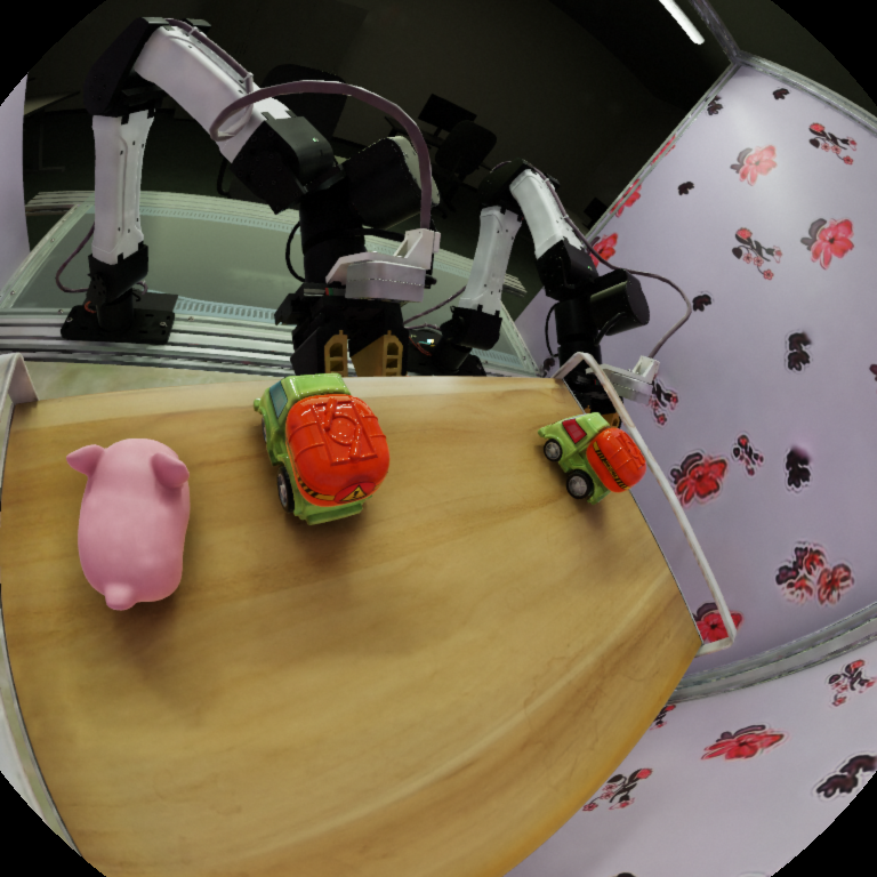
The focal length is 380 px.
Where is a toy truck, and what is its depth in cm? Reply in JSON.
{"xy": [339, 458], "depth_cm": 8.8}
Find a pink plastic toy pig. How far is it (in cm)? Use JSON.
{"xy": [115, 534], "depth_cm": 5.8}
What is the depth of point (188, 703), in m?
0.064
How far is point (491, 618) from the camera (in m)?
0.122
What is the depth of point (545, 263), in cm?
46.1
